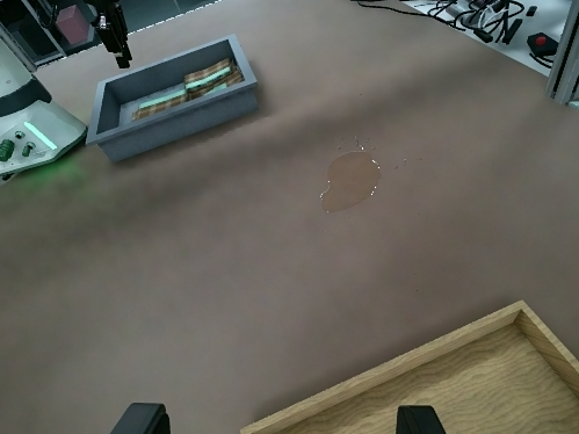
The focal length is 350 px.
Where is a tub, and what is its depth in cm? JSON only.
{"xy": [153, 77], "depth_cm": 92.1}
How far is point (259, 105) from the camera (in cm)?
80.5
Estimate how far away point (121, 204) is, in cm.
68.2
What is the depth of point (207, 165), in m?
0.703
